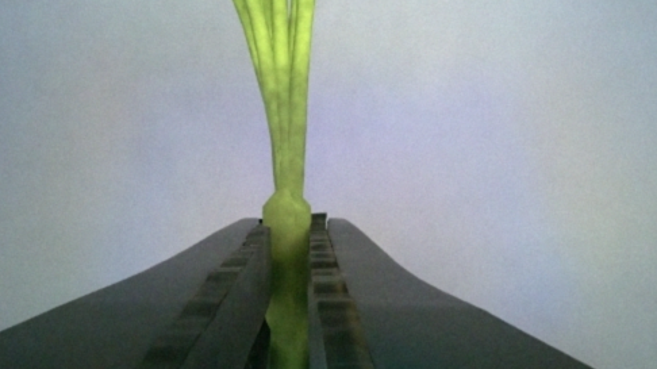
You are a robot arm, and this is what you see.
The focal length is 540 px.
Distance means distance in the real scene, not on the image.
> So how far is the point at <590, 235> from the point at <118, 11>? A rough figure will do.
14in
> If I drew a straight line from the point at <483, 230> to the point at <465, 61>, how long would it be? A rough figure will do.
5in
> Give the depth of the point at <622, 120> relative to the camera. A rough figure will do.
14in
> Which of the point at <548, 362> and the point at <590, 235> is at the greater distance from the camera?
the point at <590, 235>
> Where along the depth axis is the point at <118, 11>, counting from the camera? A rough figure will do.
13in
